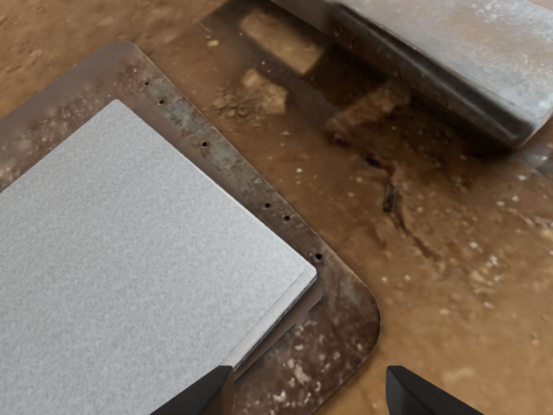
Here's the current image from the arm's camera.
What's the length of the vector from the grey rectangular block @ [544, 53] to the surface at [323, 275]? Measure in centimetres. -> roughly 27.8 centimetres
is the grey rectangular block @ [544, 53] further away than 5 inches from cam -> yep
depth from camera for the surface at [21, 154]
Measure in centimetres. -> roughly 44.2 centimetres
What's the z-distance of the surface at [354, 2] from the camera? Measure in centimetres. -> roughly 37.2 centimetres
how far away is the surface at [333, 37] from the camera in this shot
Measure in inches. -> roughly 16.5 inches
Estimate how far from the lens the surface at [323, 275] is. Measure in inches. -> roughly 11.6 inches
